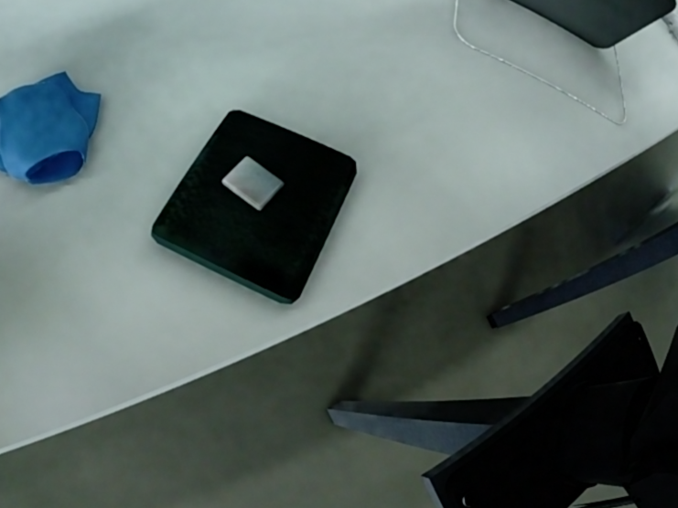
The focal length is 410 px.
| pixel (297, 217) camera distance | 23.4 cm |
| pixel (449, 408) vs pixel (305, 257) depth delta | 16.5 cm |
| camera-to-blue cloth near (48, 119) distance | 21.6 cm |
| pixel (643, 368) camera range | 24.3 cm |
